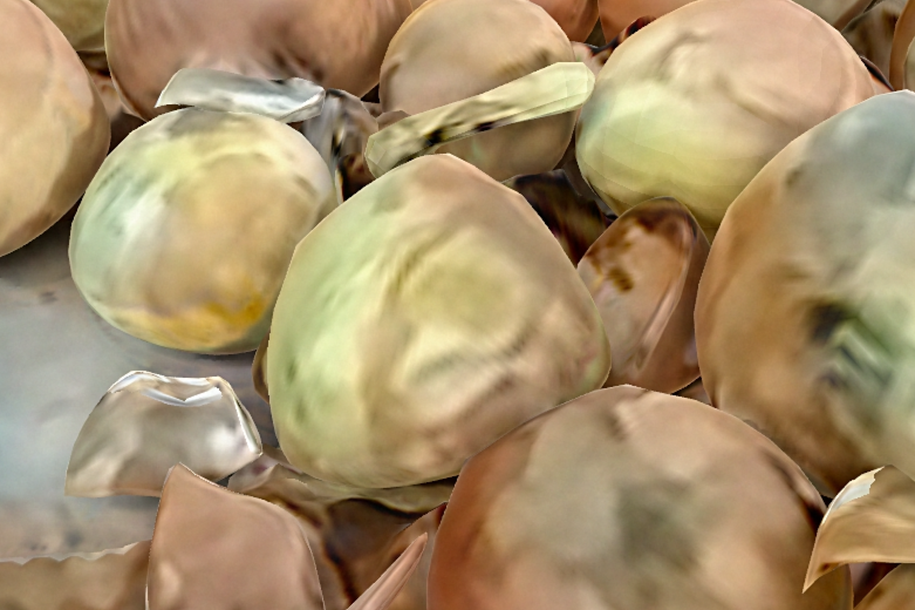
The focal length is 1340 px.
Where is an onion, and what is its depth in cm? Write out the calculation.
Position in the image: (452, 353)
Endpoints: (271, 414), (558, 241)
Apparent size = sqrt((558 - 271)**2 + (414 - 241)**2) = 335 px
Real size ~ 8.0 cm
Depth = focal length * real size / apparent size = 1340 * 8.0 / 335 = 32.0 cm
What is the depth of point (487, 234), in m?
0.31
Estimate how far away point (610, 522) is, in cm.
26.2
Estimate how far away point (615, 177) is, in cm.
36.7
